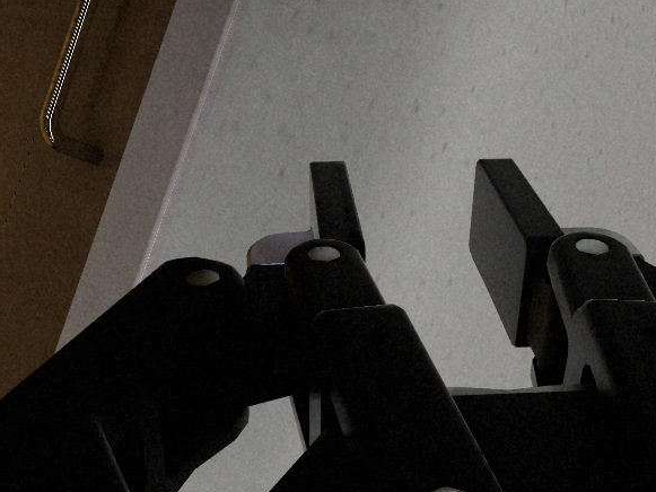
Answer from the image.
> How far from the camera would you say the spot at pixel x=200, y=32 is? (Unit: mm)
about 275mm
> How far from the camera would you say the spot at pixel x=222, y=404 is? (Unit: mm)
about 123mm
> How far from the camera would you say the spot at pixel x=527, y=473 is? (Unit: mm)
about 89mm
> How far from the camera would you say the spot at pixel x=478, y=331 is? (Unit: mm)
about 388mm
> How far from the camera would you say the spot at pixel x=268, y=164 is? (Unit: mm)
about 288mm
